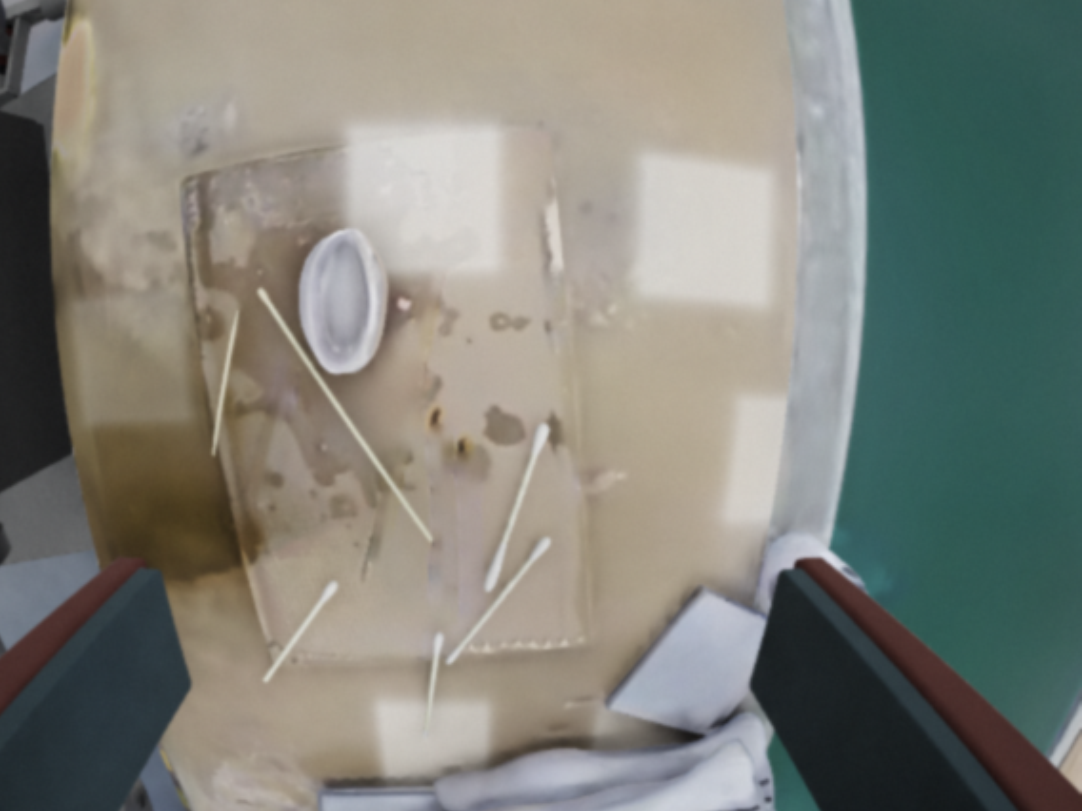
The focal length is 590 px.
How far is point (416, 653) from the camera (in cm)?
24.1
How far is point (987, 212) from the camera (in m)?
0.19
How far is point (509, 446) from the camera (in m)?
0.21
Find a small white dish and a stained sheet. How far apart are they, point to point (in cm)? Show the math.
Small white dish: pixel (328, 275), depth ≈ 18.4 cm
Stained sheet: pixel (501, 364), depth ≈ 20.3 cm
Difference in the image plane ≈ 6.5 cm
Depth difference = 20.3 - 18.4 = 1.9 cm
Distance = √(difference in the image plane² + depth difference²) = √(6.5² + 1.9²) = 6.8 cm
